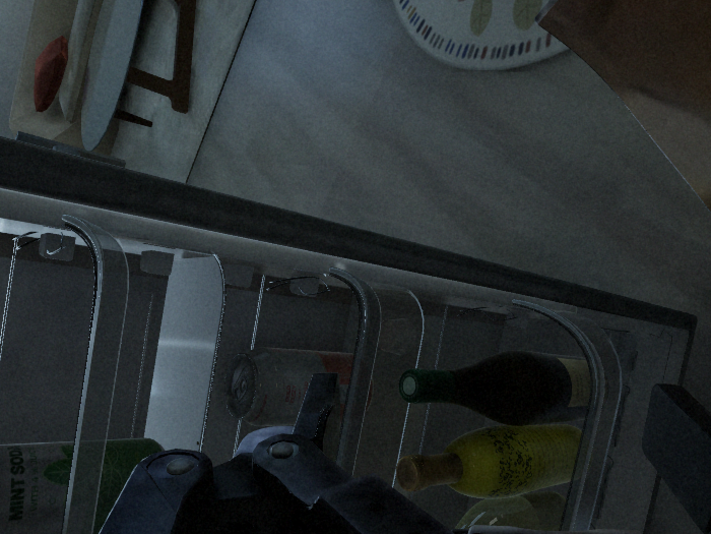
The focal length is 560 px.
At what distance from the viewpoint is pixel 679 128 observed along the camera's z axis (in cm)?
63.4

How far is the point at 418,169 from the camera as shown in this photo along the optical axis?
186.5 centimetres

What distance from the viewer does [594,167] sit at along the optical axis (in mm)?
1361

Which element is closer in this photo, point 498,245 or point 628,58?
point 628,58

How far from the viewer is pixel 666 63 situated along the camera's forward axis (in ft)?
2.187

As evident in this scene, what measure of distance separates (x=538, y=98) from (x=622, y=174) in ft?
1.153

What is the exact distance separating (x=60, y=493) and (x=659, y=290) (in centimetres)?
118.9

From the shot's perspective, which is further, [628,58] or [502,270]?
[628,58]

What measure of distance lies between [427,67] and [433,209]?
48.5cm

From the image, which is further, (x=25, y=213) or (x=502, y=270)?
(x=502, y=270)

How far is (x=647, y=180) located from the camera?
125.0cm

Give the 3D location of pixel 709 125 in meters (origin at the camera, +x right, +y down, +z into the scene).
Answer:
(0.388, -0.152, 0.610)

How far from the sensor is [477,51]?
5.678 ft

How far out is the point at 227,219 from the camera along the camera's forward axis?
0.433m

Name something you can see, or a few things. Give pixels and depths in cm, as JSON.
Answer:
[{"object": "dark wine bottle", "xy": [547, 398], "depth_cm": 50.7}, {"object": "yellow bottle", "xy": [492, 468], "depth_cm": 48.2}]

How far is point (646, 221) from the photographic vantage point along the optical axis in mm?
1234

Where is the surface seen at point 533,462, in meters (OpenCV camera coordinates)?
(0.171, 0.187, 0.510)

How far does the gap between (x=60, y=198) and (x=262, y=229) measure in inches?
5.45
